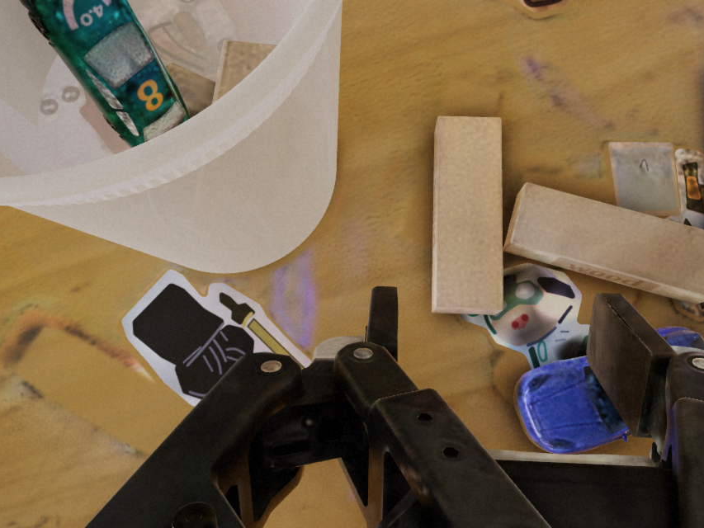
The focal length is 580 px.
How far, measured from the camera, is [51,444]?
21.9 centimetres

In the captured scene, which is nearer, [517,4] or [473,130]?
[473,130]

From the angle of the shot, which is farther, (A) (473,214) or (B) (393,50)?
(B) (393,50)

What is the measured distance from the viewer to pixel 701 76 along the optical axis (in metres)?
0.238

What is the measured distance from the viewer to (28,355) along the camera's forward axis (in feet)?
0.743

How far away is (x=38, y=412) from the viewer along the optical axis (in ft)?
0.728

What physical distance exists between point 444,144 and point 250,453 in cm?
14.4

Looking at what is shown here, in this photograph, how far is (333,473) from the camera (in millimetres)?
212

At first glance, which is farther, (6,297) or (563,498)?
(6,297)

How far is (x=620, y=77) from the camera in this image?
0.786 feet

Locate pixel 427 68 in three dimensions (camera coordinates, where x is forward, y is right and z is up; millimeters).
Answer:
(245, 32, 83)

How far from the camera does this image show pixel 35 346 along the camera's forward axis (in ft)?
0.745

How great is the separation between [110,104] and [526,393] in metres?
0.170

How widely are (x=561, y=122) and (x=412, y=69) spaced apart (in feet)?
0.217

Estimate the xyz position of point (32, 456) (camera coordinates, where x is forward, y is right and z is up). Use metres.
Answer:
(0.218, -0.119, -0.072)

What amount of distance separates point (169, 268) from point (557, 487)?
0.594 ft

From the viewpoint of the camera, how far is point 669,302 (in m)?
0.219

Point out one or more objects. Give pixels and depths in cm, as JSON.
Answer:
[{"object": "beige block", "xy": [465, 184], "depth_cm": 21.7}, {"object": "wooden block", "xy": [554, 237], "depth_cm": 21.1}]
